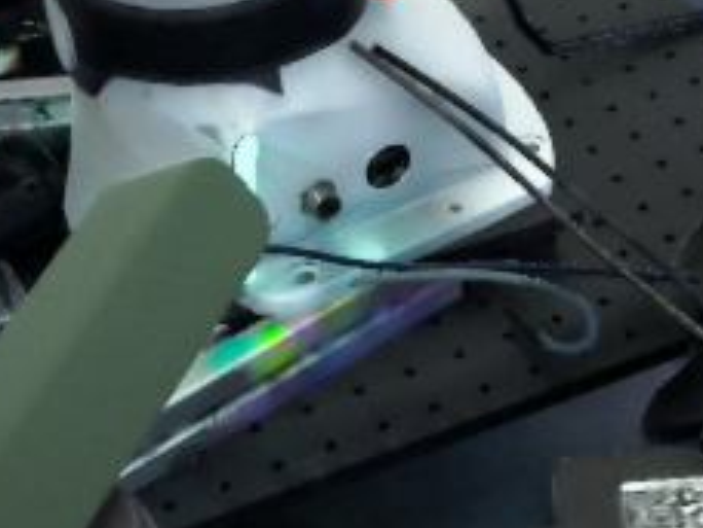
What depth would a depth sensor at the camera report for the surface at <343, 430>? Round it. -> 95 cm
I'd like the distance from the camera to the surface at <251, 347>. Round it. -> 94 cm
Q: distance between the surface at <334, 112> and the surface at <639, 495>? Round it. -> 21 cm
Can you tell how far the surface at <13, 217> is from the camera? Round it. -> 101 cm
